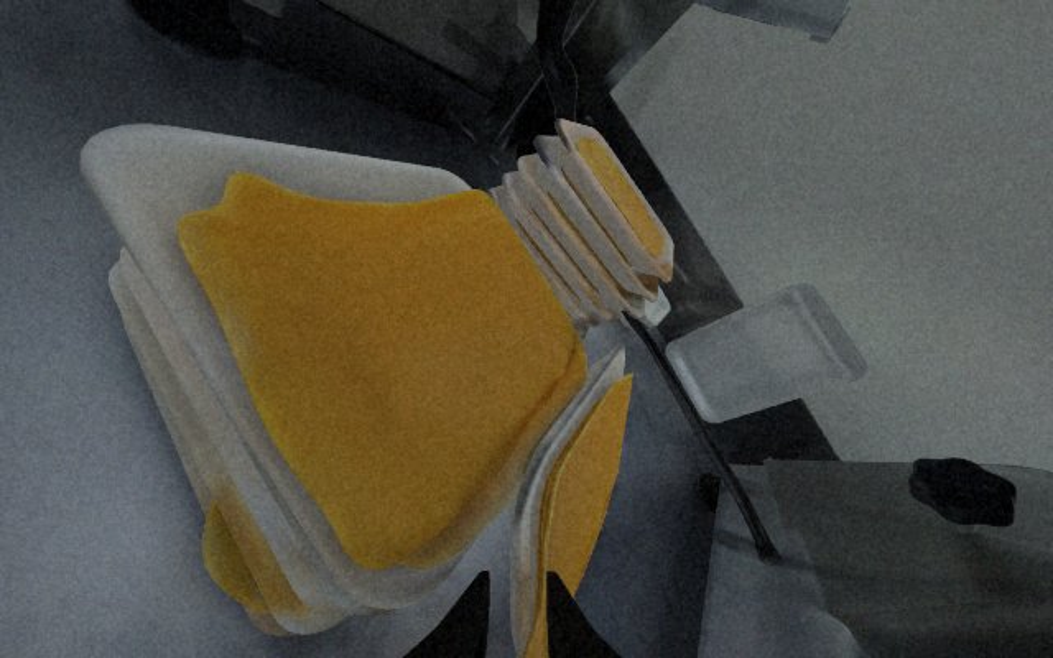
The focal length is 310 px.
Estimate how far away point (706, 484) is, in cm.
36.2
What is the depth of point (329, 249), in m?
0.10
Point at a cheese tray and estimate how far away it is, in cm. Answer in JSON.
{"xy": [583, 472], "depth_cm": 17.6}
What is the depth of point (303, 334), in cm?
7.7
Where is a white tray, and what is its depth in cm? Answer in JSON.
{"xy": [785, 328], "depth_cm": 43.4}
